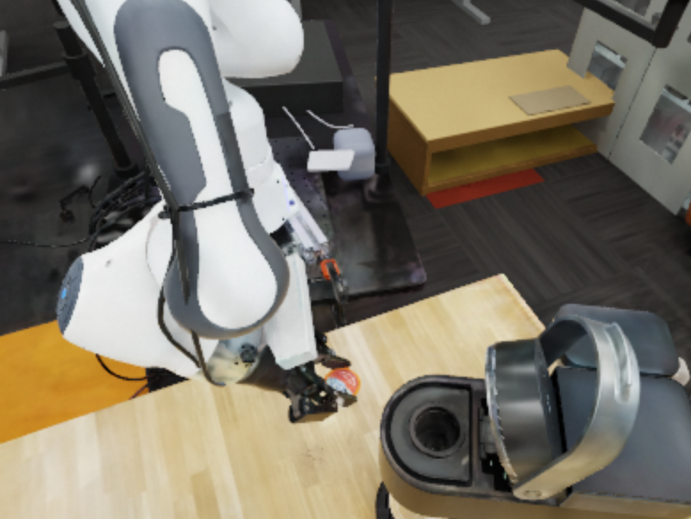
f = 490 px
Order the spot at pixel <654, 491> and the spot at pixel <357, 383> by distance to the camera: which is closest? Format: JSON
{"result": "spot at pixel <654, 491>"}
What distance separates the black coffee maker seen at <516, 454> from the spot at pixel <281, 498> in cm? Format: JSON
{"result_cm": 42.8}
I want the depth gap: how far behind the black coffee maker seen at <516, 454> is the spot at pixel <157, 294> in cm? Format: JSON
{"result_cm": 12.2}
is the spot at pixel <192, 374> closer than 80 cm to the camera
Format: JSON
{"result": true}
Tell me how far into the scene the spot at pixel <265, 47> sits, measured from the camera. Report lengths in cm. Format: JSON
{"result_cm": 68.4}
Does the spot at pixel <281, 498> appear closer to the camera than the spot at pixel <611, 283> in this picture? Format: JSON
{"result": true}
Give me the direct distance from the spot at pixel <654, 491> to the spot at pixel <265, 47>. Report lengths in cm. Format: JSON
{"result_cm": 67.1}
